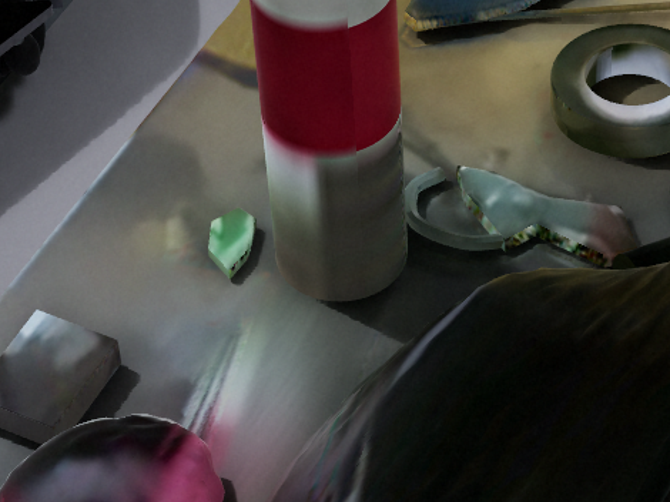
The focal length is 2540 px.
Let me know the depth of the small grey box at (x=60, y=352). Report lengths in m. Format: JSON
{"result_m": 0.965}
Say the depth of the spot at (x=342, y=285). Report lengths in m. Format: JSON
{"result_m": 0.988}
Say which is more distant from the camera: the spot at (x=310, y=13) or the tape roll at (x=669, y=62). Format: JSON
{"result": "tape roll at (x=669, y=62)"}
